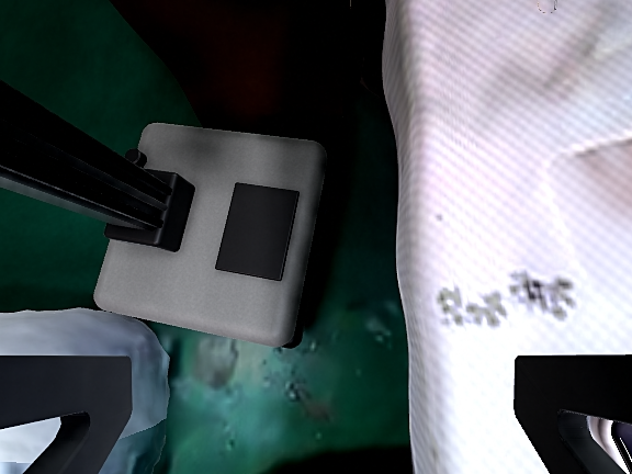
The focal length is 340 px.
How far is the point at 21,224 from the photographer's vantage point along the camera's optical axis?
1.06 meters

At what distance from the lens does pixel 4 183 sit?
44.7cm

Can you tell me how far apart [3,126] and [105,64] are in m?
0.95

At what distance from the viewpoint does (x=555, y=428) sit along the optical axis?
66mm

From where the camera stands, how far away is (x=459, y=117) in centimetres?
20.3

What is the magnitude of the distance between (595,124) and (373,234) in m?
0.71

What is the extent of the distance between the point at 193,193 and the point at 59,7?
1.04 m

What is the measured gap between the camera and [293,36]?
67.1 centimetres

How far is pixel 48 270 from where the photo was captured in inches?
39.84

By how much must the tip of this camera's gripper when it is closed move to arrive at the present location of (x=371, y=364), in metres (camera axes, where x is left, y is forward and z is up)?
(-0.135, 0.758, -0.280)

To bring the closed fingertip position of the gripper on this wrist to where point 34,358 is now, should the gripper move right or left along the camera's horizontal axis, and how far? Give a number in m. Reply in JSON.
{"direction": "left", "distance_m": 0.046}

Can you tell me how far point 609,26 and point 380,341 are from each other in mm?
751

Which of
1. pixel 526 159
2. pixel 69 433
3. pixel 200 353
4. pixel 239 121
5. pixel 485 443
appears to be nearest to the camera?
pixel 69 433

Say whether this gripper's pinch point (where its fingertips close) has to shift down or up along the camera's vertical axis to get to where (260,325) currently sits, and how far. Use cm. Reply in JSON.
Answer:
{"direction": "down", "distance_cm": 14.7}

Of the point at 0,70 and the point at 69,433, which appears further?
the point at 0,70

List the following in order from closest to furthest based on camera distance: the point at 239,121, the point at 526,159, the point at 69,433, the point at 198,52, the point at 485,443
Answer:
the point at 69,433, the point at 485,443, the point at 526,159, the point at 198,52, the point at 239,121

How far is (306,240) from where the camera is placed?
74.5 cm

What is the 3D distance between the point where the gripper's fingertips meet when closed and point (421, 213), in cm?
14.1

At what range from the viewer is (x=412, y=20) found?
224mm

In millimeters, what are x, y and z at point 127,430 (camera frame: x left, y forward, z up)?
(398, 728, -410)

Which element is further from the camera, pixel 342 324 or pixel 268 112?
pixel 268 112

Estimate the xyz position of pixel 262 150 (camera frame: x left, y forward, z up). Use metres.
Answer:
(0.121, 0.782, 0.197)

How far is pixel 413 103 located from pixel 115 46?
129.5 centimetres

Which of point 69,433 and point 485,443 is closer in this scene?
point 69,433

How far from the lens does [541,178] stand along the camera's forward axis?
0.19 metres

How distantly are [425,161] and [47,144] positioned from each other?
0.47 metres

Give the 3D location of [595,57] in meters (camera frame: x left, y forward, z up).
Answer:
(-0.164, 0.199, 0.105)
